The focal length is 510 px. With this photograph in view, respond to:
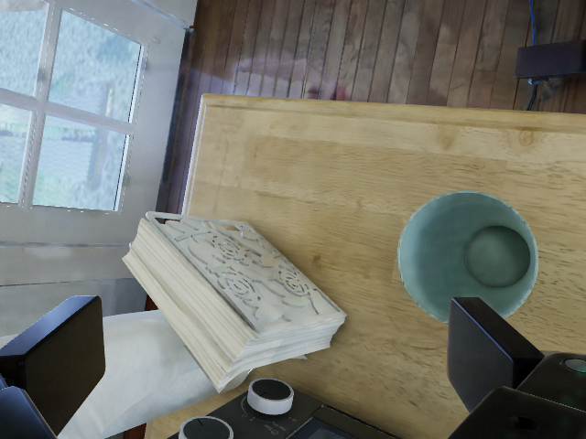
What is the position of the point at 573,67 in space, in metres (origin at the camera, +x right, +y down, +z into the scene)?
(0.613, -0.333, 1.107)

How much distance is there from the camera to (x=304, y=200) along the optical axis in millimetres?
543

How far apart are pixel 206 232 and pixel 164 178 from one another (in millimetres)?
1478

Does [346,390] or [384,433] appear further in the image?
[346,390]

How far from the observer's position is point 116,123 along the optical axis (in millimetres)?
1702

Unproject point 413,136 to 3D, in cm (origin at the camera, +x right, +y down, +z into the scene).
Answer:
(11.5, -7.9, 48.4)

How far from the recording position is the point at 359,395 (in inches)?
19.62

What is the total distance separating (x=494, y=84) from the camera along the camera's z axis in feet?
4.32

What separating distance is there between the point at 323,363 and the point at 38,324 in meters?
0.44

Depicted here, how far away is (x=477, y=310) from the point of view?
11.3cm

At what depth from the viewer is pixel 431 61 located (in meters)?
1.41

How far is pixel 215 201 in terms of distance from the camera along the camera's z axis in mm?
606

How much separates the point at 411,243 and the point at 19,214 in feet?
4.66

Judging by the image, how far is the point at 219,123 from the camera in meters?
0.61

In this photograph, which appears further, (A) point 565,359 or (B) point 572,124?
(B) point 572,124

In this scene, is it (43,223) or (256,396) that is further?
(43,223)

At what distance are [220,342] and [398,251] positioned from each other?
0.15 meters

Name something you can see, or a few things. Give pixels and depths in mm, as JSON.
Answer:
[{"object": "napkin holder", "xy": [187, 224], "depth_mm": 476}]
